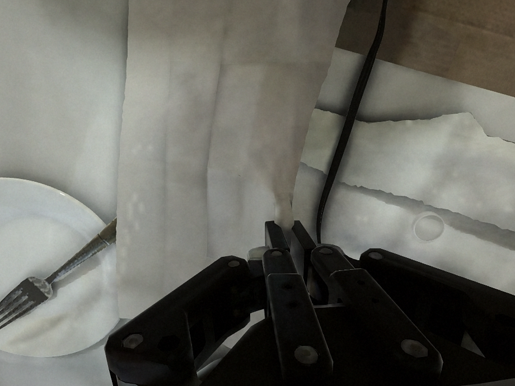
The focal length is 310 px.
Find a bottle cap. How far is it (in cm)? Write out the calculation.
Location: (429, 224)
Opposite edges: (428, 211), (428, 241)
Span in pixels = 241 - 211 = 30 px
Real span ~ 2.6 cm
Depth = focal length * real span / span in pixels = 310 * 2.6 / 30 = 26.9 cm
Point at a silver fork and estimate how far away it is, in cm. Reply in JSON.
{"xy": [104, 238], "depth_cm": 24.8}
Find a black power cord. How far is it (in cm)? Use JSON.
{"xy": [380, 32], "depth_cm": 22.3}
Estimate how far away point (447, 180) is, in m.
0.236
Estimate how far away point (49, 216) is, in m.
0.258
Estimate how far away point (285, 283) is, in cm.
9.7
